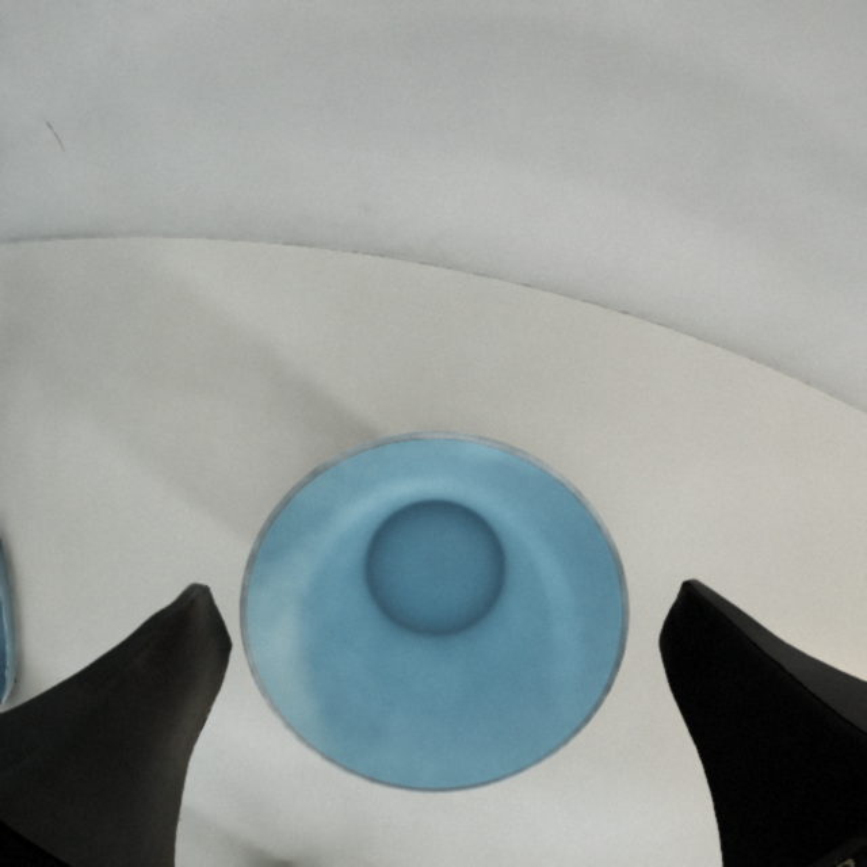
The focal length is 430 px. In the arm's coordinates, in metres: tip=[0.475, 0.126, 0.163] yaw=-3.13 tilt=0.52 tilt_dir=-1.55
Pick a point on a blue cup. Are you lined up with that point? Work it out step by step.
Blue cup: at (461, 542)
Where the gripper would land: (445, 577)
Offset right in the picture: about 0.005 m
Offset up in the picture: about 0.013 m
Picture right, in the arm's axes = (cos(yaw), sin(yaw)) = (cos(-3.13), sin(-3.13)) = (-1.000, -0.012)
Picture up, in the arm's axes = (-sin(yaw), cos(yaw)) = (0.012, -1.000)
Move = offset right * picture right + offset up * picture up = 0.005 * (-1.000, -0.012) + 0.013 * (0.012, -1.000) = (-0.005, -0.013) m
Goal = tip + move = (0.475, 0.126) + (-0.005, -0.013) = (0.470, 0.113) m
Length of the move = sqrt((-0.005)^2 + (-0.013)^2) = 0.014 m
Lined up (within 0.02 m)? 0.014 < 0.02, so yes
